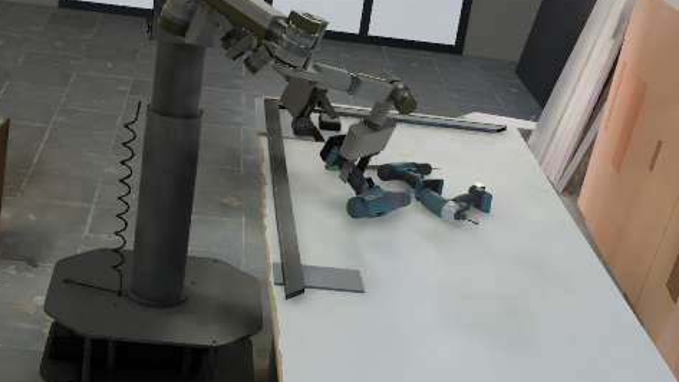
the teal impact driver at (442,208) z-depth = 3.33 m
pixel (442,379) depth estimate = 2.54 m
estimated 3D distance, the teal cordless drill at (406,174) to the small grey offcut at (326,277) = 0.71 m
